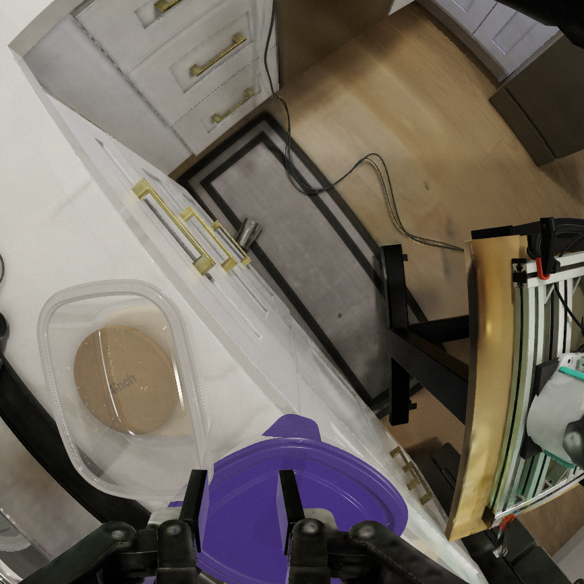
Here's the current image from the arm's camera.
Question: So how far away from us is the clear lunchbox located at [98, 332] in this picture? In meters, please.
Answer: 0.235 meters

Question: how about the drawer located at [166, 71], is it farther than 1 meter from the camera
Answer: Nope

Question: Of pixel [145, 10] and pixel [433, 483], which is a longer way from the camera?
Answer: Pixel [433, 483]

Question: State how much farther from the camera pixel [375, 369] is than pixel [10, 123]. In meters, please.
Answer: 1.004 meters

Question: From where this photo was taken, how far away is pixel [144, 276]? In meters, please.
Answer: 0.247 meters

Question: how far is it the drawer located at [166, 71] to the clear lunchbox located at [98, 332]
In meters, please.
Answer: 0.584 meters

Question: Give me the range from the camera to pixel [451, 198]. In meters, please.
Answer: 1.193 meters

